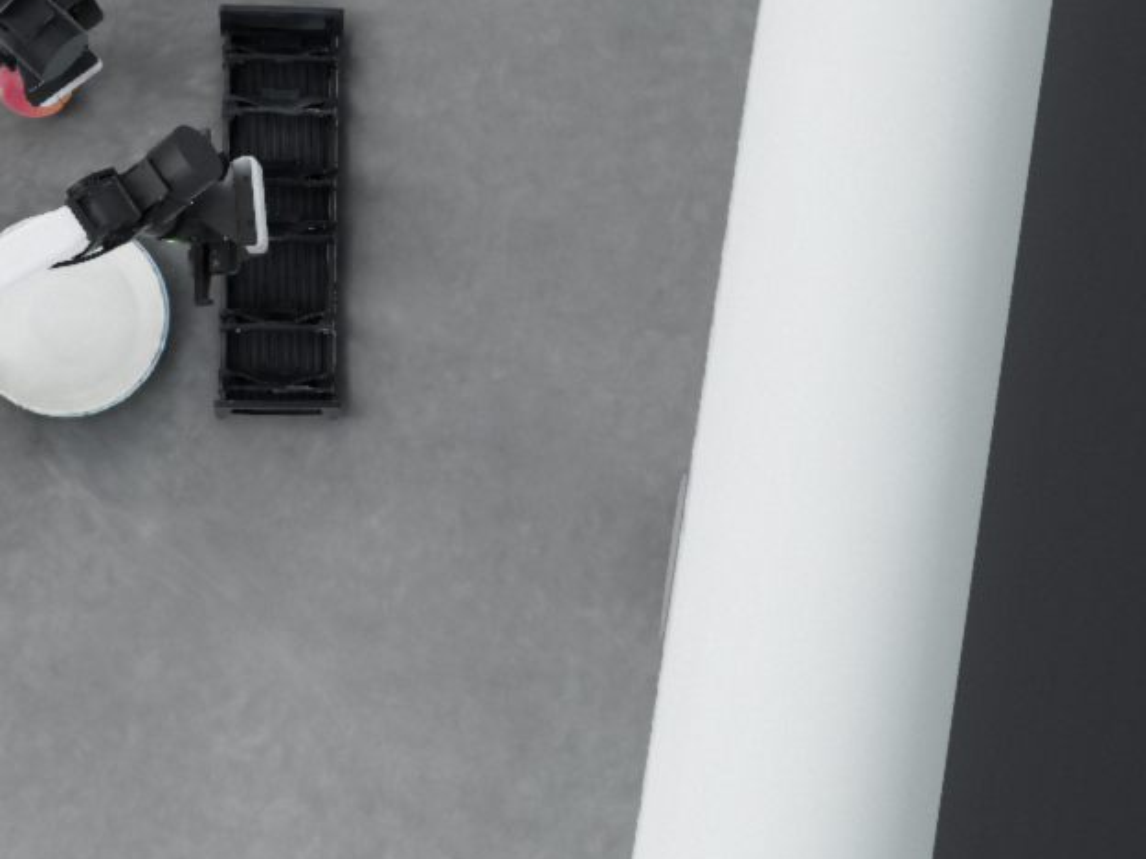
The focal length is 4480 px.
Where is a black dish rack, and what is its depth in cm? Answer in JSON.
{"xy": [285, 355], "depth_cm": 439.8}
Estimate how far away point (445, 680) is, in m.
4.383
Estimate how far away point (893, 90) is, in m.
3.087
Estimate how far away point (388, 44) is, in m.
4.455
